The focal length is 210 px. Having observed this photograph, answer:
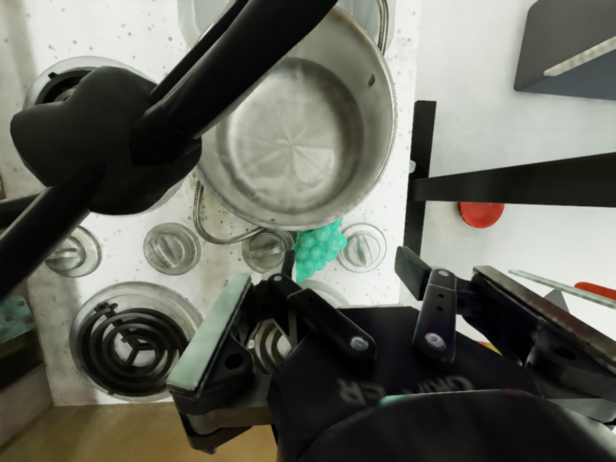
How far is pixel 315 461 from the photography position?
3.9 cm

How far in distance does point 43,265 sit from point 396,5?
0.41 metres

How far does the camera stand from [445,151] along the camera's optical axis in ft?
2.53

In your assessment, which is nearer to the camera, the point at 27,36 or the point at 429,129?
the point at 27,36

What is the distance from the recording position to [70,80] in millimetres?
172

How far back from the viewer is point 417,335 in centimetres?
7.2

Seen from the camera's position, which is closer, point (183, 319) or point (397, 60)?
point (397, 60)

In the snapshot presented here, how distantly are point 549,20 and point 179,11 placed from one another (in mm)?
1050

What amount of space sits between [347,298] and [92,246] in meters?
0.26

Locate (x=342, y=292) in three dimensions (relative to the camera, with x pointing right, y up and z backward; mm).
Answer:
(38, -67, -230)

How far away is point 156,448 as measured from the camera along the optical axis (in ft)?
0.65

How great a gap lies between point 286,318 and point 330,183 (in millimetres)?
122

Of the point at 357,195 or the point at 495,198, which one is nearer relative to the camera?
the point at 357,195

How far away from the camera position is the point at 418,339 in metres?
0.07

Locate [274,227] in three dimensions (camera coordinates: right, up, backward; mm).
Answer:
(-21, 2, -134)

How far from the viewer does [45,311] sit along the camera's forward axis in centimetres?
21.6

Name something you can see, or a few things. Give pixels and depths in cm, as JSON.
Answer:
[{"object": "hob knob", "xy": [358, 248], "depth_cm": 20.9}]

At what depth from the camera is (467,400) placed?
0.115 ft
